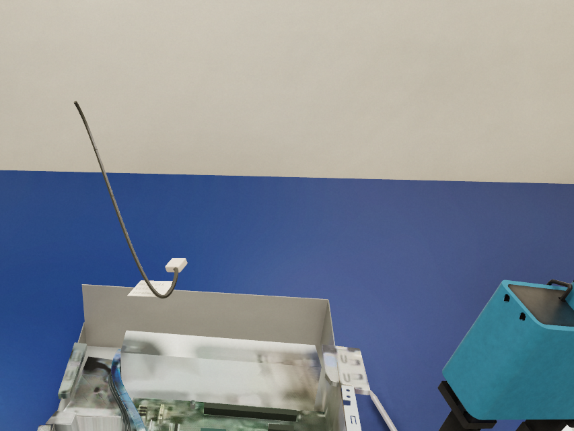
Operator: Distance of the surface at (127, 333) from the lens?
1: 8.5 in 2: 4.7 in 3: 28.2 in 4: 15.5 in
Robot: 3
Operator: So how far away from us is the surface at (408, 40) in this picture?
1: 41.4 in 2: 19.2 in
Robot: 1
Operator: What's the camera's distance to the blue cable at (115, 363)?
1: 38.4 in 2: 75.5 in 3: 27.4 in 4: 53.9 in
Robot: 3
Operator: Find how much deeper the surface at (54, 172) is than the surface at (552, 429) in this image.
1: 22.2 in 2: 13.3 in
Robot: 1
